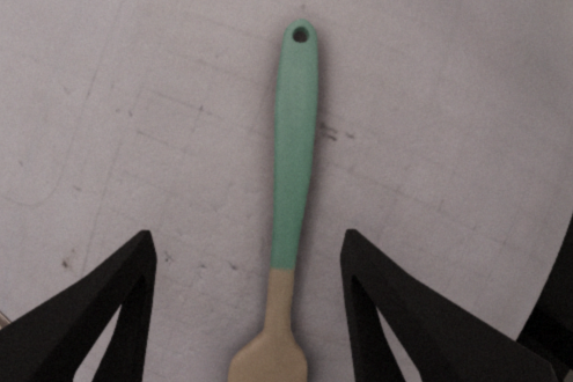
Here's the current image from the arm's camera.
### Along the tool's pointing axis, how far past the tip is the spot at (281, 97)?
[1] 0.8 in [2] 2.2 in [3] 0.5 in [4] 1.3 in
2

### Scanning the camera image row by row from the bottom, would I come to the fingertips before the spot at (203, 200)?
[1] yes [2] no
1

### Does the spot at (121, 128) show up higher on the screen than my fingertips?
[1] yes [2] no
1

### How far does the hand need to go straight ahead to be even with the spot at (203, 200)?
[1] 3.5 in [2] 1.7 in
2

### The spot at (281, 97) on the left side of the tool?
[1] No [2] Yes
1

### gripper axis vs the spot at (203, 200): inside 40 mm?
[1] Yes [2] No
1

